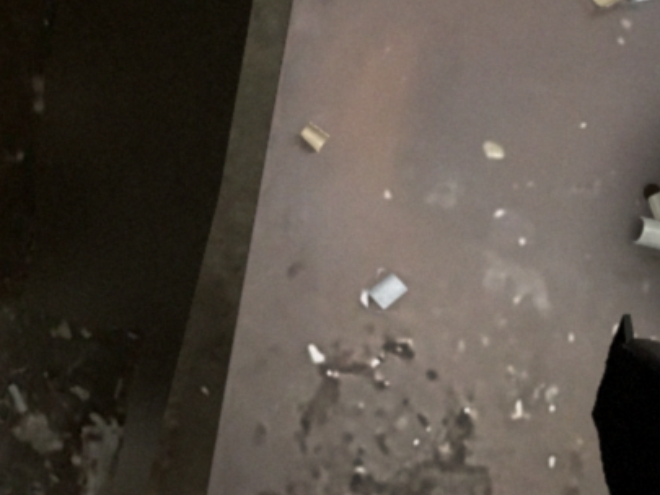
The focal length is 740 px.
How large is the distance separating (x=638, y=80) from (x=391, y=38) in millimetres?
127

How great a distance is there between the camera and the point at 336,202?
37.6cm

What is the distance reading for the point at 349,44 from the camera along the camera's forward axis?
369mm

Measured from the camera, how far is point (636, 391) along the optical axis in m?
0.077

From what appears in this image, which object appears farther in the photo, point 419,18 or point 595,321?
point 595,321

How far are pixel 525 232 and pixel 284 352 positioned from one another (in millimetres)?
138

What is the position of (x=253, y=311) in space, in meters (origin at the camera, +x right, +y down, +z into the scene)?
(-0.039, 0.033, 0.377)

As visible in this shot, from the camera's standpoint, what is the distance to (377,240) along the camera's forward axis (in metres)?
0.380

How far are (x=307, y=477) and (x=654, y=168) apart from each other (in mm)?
238

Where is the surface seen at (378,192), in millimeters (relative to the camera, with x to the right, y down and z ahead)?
(25, -28, 378)

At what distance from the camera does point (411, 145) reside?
37.8cm

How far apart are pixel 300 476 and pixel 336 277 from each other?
105 mm

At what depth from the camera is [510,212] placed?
0.387 m

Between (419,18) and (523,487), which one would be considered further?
(523,487)

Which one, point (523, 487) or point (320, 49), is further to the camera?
point (523, 487)

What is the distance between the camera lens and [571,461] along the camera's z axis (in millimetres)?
403

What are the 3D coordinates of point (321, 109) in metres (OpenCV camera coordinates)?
(-0.004, -0.070, 0.371)

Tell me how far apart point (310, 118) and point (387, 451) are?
17.6 cm

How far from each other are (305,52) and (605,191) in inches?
6.65

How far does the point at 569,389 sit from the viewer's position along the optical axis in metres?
0.399

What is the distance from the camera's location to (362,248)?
0.380 meters
